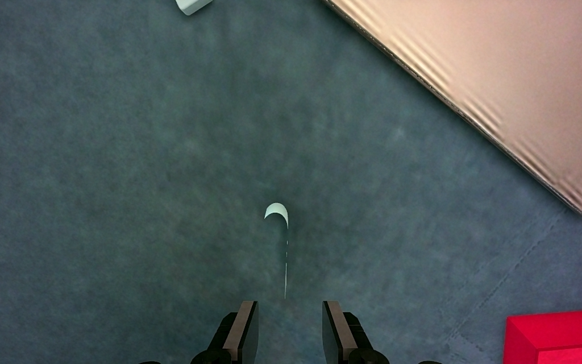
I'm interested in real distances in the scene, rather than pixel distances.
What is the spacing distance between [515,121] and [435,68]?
59mm

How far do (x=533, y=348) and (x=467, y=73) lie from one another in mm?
200

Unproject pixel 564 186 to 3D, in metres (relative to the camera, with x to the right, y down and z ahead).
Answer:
(0.172, 0.003, 0.164)

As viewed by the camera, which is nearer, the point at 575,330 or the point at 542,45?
the point at 542,45

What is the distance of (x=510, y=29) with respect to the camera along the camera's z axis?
0.14 m

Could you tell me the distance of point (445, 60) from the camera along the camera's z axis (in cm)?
14.5

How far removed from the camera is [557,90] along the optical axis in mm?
149

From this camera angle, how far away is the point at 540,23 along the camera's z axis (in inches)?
5.53

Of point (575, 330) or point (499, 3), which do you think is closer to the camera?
point (499, 3)

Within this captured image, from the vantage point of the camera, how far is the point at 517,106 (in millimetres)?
151

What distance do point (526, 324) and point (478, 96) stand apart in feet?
0.59

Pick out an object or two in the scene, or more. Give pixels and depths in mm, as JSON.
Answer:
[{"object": "thin curved strip", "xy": [277, 208], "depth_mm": 170}]

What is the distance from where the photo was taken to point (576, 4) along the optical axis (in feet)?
0.45

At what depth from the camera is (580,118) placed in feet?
0.50

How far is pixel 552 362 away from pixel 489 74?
8.17 inches

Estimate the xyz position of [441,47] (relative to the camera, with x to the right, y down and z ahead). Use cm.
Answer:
(8.3, -7.4, 14.4)

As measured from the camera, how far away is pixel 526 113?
152 millimetres

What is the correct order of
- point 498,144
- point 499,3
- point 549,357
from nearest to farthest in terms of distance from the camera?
point 499,3 < point 498,144 < point 549,357
